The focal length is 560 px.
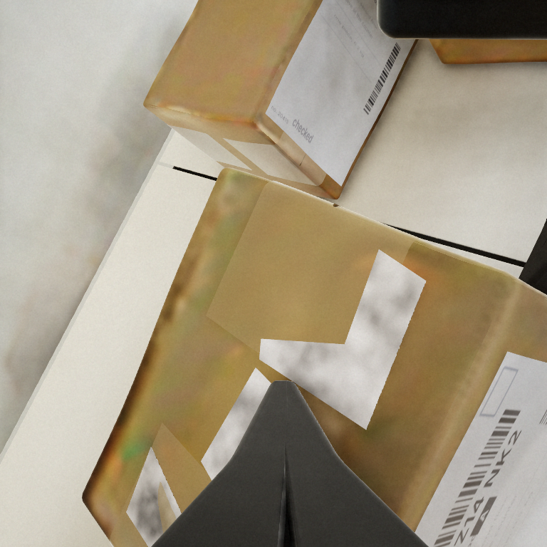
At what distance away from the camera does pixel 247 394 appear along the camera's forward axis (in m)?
0.123

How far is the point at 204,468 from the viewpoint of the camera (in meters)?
0.128

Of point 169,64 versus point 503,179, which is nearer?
point 503,179

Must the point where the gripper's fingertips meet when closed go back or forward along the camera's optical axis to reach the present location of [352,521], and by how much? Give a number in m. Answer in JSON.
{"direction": "back", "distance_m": 0.052}

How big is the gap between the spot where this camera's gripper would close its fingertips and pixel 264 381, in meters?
0.008

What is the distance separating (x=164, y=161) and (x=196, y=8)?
142 millimetres

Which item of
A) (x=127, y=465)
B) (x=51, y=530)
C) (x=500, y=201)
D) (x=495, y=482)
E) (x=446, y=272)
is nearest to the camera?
(x=446, y=272)

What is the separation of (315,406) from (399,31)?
7.2 centimetres

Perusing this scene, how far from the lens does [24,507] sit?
0.404 meters

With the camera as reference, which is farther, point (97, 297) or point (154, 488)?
point (97, 297)

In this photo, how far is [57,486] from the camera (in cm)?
39.1

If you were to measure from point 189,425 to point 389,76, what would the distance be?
26.1 cm

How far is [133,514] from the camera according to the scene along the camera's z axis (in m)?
0.140

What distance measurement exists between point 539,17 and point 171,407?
0.372 feet

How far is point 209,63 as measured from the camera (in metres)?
0.309

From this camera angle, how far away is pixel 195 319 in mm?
142

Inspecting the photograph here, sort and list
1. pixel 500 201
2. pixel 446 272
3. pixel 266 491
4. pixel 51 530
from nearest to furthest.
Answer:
pixel 266 491 → pixel 446 272 → pixel 500 201 → pixel 51 530

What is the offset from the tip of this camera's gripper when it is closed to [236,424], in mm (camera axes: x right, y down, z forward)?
(-10, 6, 9)

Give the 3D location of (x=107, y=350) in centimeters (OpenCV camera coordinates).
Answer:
(-12.2, 5.7, 41.2)

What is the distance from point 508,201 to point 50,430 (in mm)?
352

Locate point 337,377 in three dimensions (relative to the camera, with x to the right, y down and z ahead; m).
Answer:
(0.012, 0.020, 0.109)

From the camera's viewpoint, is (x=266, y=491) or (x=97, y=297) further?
(x=97, y=297)

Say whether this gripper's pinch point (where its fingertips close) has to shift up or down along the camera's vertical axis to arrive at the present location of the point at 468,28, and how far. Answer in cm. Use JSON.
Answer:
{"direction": "up", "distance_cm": 6.9}

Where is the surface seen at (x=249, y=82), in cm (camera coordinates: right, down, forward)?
(-1.2, -9.6, 28.1)

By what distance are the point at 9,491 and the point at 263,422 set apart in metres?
0.411

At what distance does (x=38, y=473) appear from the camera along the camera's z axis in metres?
0.409

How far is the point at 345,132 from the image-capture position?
31.7 centimetres
